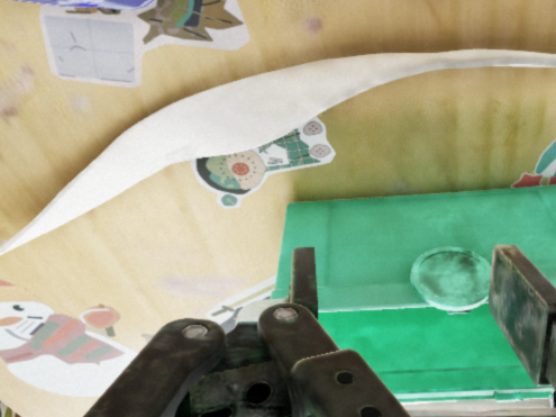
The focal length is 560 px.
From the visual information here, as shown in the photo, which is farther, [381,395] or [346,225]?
[346,225]

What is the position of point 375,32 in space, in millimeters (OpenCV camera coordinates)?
(34, -61, 187)

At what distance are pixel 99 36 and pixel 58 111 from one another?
0.132ft

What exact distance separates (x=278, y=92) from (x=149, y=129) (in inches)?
2.20

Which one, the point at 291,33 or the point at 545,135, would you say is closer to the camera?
the point at 291,33

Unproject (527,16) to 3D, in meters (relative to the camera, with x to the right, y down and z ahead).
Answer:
(0.084, -0.065, 0.180)

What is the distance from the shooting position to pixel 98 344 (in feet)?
1.14

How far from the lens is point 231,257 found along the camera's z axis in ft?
0.92

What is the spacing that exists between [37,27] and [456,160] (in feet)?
0.55

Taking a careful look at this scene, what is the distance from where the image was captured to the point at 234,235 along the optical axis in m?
0.27

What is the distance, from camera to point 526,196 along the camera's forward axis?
0.768ft

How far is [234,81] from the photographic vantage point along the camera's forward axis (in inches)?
7.71

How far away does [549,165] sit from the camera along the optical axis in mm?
228

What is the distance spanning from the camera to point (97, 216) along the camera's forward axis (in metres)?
0.26

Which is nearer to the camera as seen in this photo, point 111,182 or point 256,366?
point 256,366

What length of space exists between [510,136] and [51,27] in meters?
0.18

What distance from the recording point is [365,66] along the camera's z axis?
17.7 cm
